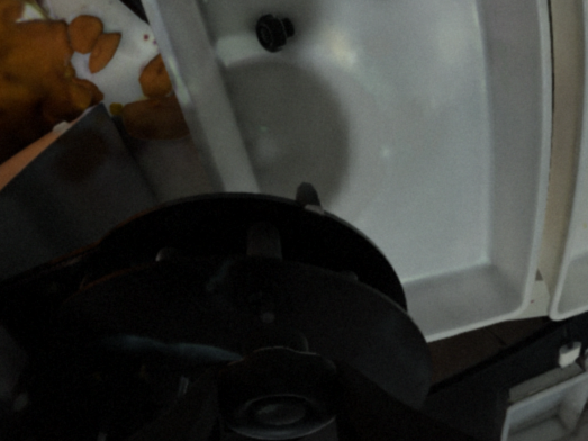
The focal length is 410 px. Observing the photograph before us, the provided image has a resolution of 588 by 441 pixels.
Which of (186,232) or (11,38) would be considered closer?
(186,232)

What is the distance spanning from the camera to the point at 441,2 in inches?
13.21

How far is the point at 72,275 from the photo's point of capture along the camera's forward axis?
0.184m

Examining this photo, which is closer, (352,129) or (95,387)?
(95,387)

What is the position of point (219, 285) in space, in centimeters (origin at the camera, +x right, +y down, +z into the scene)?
(-2.6, 2.2, 14.0)

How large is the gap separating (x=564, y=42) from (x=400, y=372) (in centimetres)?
36.5

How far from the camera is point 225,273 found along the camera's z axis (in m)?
0.138

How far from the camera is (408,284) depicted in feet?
1.688

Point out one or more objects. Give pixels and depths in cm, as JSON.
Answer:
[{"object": "small shallow tub", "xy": [562, 397], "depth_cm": 73.1}]

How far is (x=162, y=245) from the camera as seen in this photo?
0.181 metres

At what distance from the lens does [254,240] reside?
16.5cm

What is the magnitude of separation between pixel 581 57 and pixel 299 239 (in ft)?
1.038

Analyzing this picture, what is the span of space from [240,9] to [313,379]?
0.335m

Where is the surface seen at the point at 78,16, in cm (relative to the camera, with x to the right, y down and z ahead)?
(-20.1, -19.6, 32.0)

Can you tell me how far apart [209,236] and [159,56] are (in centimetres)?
25.0

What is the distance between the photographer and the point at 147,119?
37.5 centimetres

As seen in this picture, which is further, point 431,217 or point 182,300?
point 431,217

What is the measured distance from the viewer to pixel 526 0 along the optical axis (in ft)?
0.890
